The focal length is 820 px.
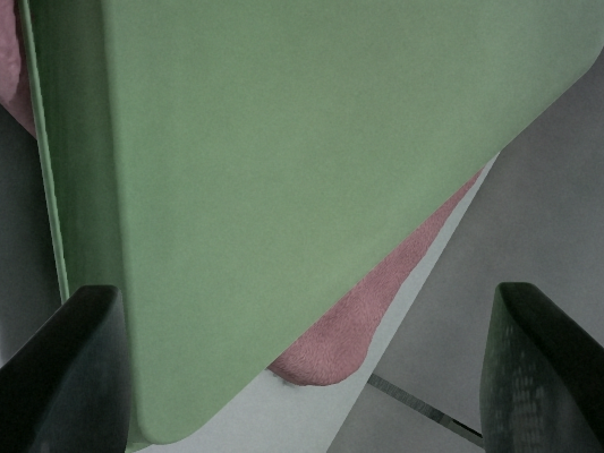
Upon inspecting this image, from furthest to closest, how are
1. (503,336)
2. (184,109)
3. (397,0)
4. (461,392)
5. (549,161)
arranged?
(549,161) > (461,392) > (397,0) > (184,109) > (503,336)

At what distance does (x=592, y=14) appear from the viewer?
1.308 ft

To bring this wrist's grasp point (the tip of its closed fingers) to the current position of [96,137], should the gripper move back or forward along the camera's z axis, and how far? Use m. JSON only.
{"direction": "forward", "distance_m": 0.037}

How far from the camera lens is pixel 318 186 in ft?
0.764

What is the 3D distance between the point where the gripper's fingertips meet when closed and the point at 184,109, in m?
0.068

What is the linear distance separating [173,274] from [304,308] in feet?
0.254

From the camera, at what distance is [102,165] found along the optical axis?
0.523 ft

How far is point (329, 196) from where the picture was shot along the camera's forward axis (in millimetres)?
241

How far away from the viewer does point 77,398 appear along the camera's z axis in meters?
0.094

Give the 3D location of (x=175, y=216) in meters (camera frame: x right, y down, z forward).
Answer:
(-0.028, -0.002, 0.181)

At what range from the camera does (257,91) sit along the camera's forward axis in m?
0.187

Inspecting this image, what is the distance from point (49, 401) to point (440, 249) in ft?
1.226

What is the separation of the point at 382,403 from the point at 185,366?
25.1 cm

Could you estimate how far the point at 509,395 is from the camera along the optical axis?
105 millimetres

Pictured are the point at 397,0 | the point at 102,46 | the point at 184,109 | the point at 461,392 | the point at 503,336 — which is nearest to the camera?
the point at 503,336

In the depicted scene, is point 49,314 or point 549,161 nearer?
point 49,314

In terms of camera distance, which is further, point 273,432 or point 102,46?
point 273,432

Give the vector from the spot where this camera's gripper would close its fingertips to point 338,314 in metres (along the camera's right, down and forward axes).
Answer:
(0.014, 0.020, 0.209)

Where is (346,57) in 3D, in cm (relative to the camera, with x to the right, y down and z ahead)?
(1.2, -4.4, 21.5)

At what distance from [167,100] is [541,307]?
0.291ft

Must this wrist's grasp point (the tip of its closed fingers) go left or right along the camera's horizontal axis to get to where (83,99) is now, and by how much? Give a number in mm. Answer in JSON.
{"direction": "left", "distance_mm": 41}

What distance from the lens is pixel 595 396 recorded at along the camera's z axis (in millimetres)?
85

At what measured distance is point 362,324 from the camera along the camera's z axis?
0.350 meters

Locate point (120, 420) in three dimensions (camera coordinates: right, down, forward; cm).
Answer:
(-2.5, 2.7, 11.2)

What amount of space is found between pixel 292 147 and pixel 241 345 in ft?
0.199
